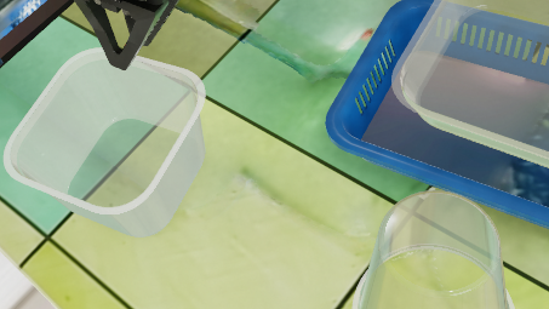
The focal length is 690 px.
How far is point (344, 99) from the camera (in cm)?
53.9
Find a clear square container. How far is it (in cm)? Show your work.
Pixel: (87, 126)
Edge pixels: (42, 91), (195, 177)
Span in the image = √((195 - 42)² + (177 - 91)²) = 176 px
True span ≈ 14.5 cm
Depth = focal length · true span / span in the image = 690 · 14.5 / 176 = 56.8 cm
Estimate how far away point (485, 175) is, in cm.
52.4
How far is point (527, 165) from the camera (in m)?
0.520
